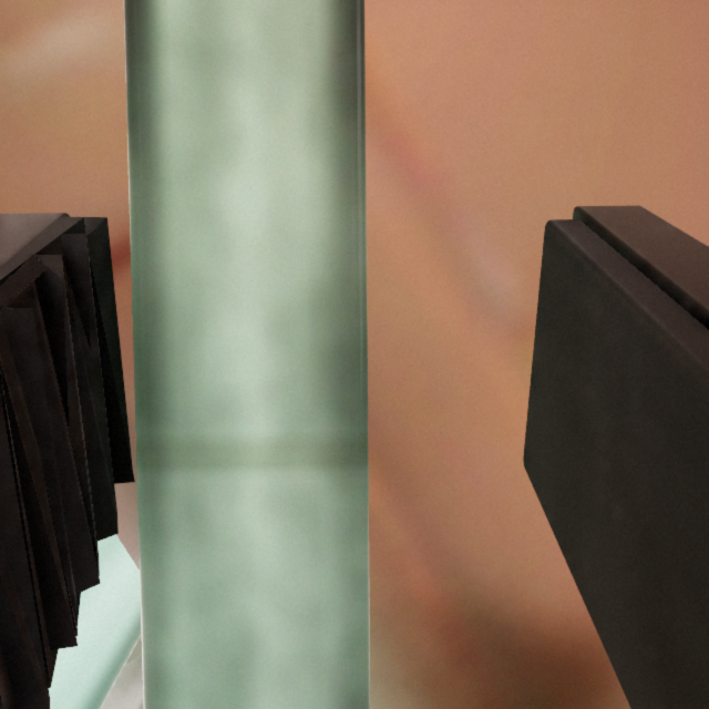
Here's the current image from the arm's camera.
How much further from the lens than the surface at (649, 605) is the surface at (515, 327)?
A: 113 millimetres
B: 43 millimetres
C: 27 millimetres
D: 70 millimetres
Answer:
D
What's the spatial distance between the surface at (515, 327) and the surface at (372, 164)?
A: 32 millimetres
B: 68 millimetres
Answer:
A
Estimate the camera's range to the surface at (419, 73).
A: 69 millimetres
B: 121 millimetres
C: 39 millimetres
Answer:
B
